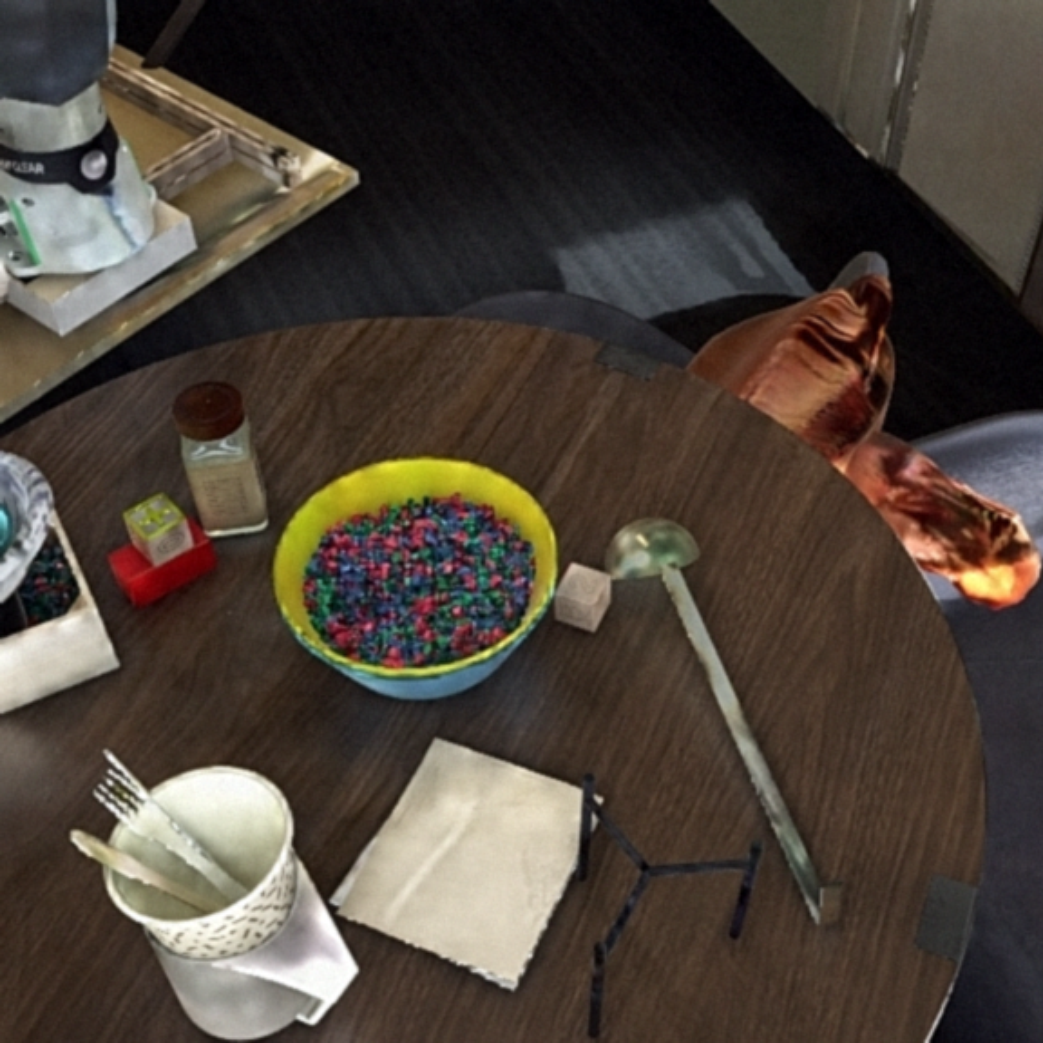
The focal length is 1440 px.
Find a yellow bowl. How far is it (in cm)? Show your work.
Position in the image: (477, 482)
Endpoints: (273, 566), (557, 566)
Span in the image = 557 - 273 = 284 px
Actual span ≈ 17.6 cm
Distance from the camera = focal length · actual span / span in the image = 1440 · 17.6 / 284 = 89.2 cm
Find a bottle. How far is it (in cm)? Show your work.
Position in the image: (216, 493)
Endpoints: (192, 489), (260, 472)
Span in the image = √((260 - 192)² + (489 - 472)²) = 70 px
Actual span ≈ 4.5 cm
Distance from the camera = focal length · actual span / span in the image = 1440 · 4.5 / 70 = 92.6 cm
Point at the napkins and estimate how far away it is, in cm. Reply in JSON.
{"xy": [421, 884], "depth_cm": 82.6}
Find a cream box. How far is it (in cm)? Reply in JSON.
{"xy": [57, 665], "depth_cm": 89.4}
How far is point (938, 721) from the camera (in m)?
0.94
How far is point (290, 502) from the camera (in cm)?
102.7
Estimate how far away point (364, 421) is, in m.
1.08
